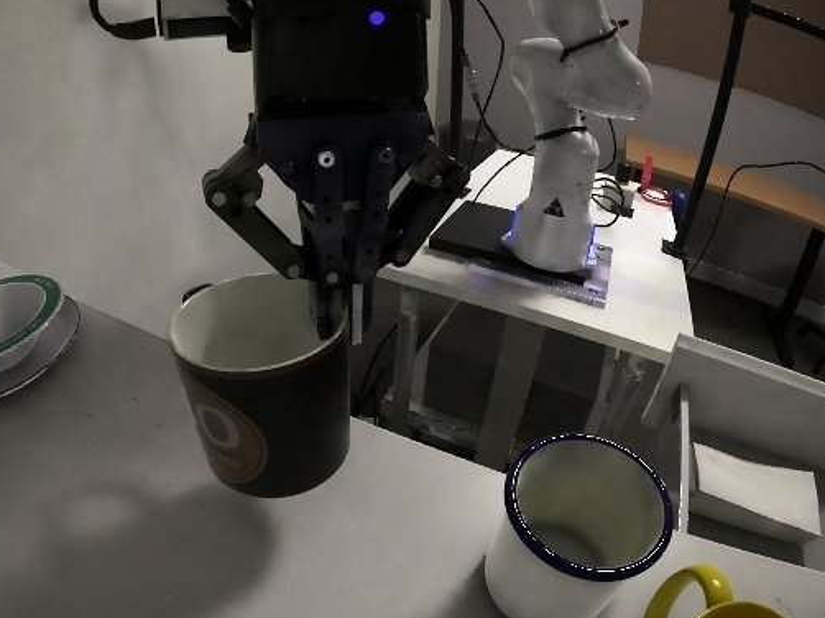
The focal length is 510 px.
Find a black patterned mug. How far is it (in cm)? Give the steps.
Location: (239, 354)
Endpoints: (258, 272), (258, 498)
Apparent size = 498 − 272 = 226 px
Physical size ≈ 12.4 cm
Distance = focal length × physical size / apparent size = 510 × 12.4 / 226 = 28.0 cm
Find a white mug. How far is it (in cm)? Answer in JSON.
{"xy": [603, 498], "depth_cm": 26.3}
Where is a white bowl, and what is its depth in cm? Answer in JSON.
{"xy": [2, 308], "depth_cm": 45.7}
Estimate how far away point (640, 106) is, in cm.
61.3
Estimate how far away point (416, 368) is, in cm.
132.7
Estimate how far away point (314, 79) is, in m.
0.166
